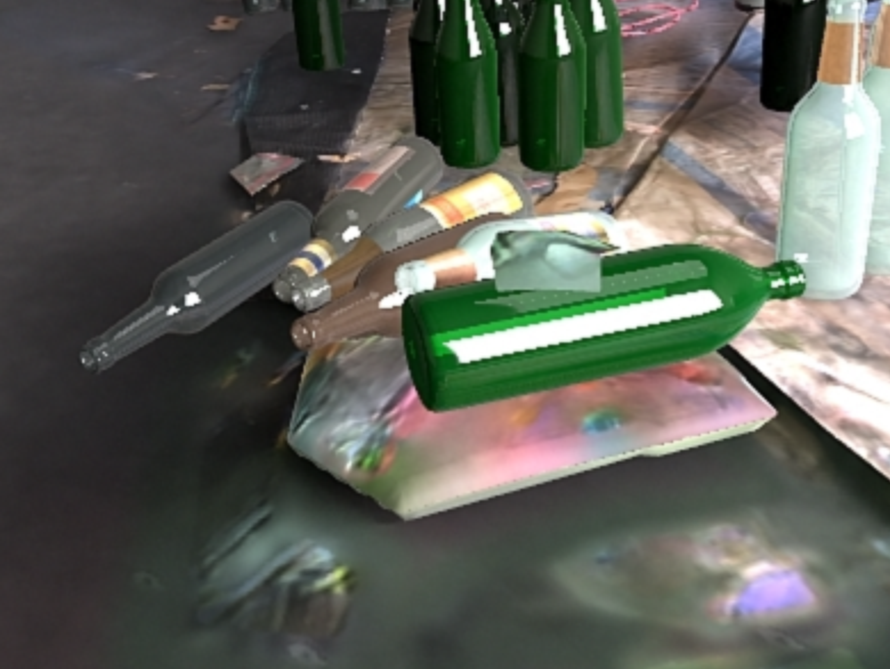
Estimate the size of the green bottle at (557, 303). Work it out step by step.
Actual size ≈ 26.1 cm
Edge pixels: (404, 336), (748, 263)
Size in the image = sqrt((748 - 404)^2 + (336 - 263)^2) = 352 px
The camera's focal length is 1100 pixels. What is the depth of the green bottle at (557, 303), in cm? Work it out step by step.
Depth = focal length * actual size / size in the image = 1100 * 26.1 / 352 = 81.6 cm
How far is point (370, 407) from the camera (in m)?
0.831
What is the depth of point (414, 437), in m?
0.788
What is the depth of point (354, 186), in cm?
109.5
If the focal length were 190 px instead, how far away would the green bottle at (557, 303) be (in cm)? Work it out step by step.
Depth = focal length * actual size / size in the image = 190 * 26.1 / 352 = 14.1 cm
